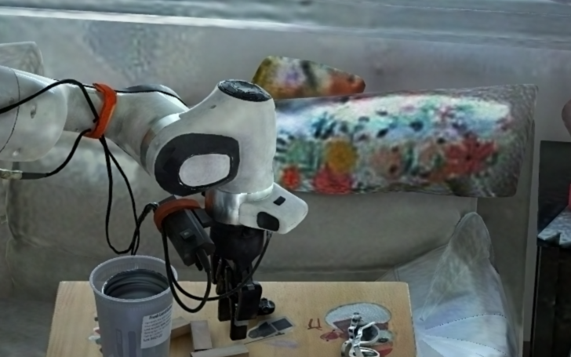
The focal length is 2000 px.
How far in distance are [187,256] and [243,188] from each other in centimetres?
11.5

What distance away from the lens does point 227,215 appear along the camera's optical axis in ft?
8.42

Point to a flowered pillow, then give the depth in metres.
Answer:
(469, 132), 3.806 metres

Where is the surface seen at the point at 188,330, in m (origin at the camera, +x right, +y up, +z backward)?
(-0.134, -0.211, -2.769)

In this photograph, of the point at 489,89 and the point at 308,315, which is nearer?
the point at 308,315

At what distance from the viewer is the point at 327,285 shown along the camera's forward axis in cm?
289.2

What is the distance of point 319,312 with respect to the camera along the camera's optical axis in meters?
2.82

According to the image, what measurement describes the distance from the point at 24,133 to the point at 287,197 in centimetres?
39.8

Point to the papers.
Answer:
(564, 224)

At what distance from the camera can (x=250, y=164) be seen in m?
2.53

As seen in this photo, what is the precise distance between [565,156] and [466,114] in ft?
1.38

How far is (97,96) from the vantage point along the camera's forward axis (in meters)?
2.52

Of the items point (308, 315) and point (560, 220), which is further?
point (560, 220)

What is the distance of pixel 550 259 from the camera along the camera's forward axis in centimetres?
390.3

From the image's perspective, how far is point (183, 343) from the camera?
2.75 metres

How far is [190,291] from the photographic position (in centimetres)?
287.2

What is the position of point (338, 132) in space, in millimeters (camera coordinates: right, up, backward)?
(102, 89, -3856)

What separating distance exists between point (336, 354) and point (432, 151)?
1130mm

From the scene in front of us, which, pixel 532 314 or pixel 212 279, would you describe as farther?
pixel 532 314
